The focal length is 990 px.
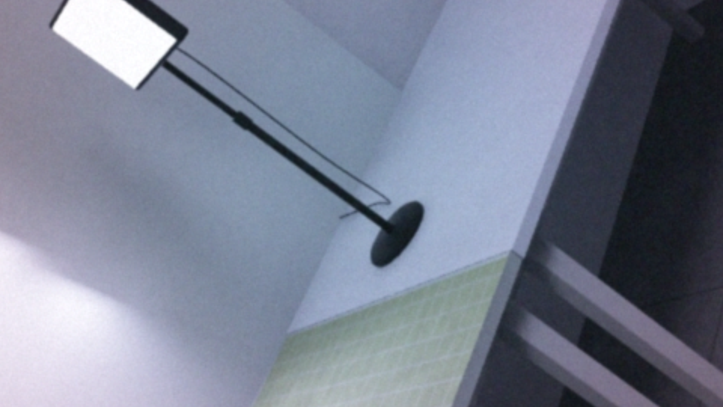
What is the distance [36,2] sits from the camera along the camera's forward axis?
2040 mm

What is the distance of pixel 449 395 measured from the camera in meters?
1.368

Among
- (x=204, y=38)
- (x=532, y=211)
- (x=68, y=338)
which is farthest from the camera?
(x=204, y=38)

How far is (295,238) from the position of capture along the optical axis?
86.44 inches

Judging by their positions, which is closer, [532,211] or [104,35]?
[532,211]

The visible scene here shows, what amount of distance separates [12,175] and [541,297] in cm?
136.2

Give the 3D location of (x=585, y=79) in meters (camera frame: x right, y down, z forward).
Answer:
(0.377, -0.210, 1.664)

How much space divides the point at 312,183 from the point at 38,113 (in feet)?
2.055

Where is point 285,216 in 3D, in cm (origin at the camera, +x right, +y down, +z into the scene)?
(-17.0, 2.9, 219.9)

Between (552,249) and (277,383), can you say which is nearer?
(552,249)

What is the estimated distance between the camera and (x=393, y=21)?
2.597 m

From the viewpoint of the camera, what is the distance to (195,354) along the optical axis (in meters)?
1.995

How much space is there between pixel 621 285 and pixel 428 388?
129.3 centimetres

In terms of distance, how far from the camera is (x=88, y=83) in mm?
2047

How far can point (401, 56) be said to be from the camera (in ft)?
8.447

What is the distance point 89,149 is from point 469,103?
78.5 cm

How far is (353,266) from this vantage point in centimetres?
202.0
